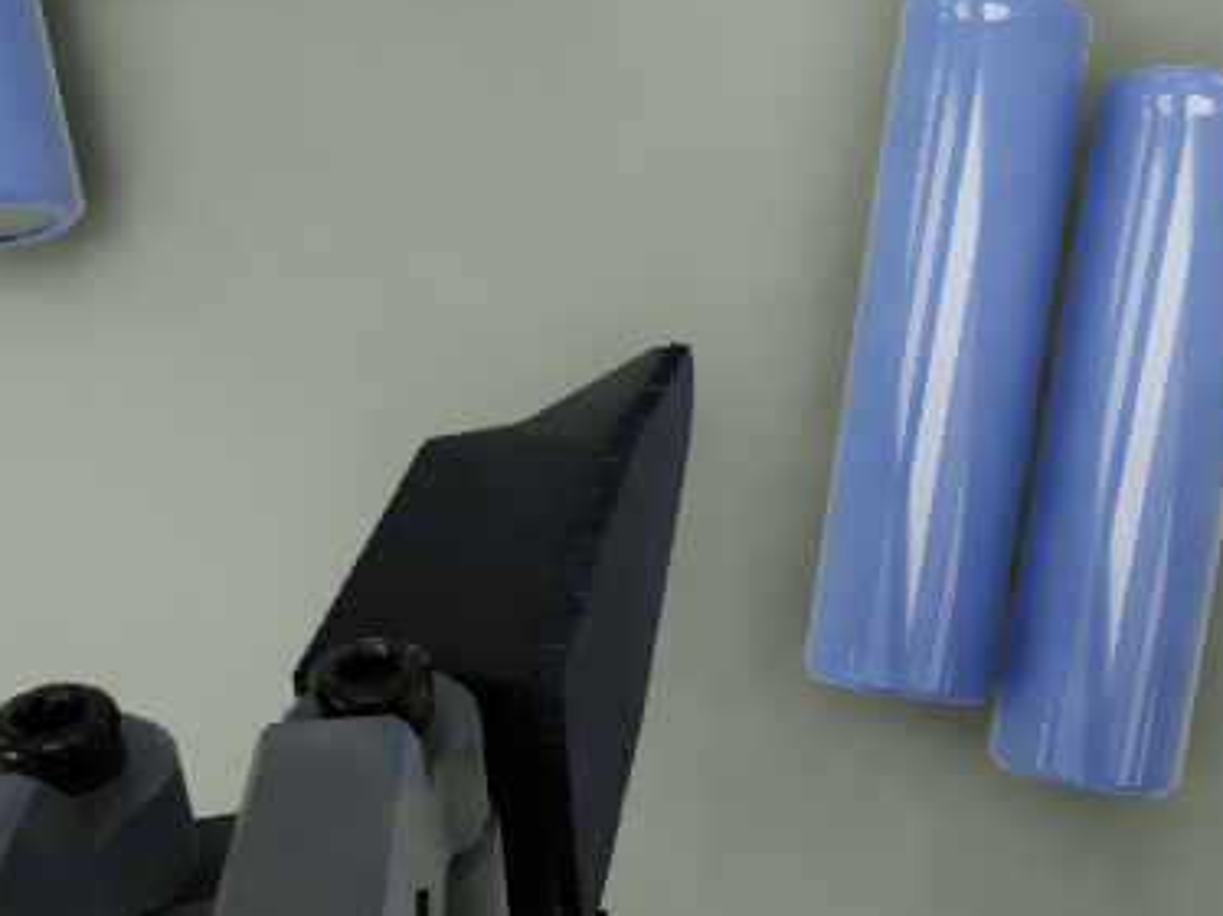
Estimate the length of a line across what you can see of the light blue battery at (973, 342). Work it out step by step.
Physical span ~ 1.8 cm
Edge pixels: (854, 324), (1042, 353)
Apparent span = sqrt((1042 - 854)**2 + (353 - 324)**2) = 190 px
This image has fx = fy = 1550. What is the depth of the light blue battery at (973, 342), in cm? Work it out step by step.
Distance from the camera = focal length * physical span / apparent span = 1550 * 1.8 / 190 = 14.7 cm
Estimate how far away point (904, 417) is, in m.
0.139
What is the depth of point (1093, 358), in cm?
14.0
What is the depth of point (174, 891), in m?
0.069
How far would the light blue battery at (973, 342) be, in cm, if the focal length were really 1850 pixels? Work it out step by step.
Distance from the camera = focal length * physical span / apparent span = 1850 * 1.8 / 190 = 17.5 cm
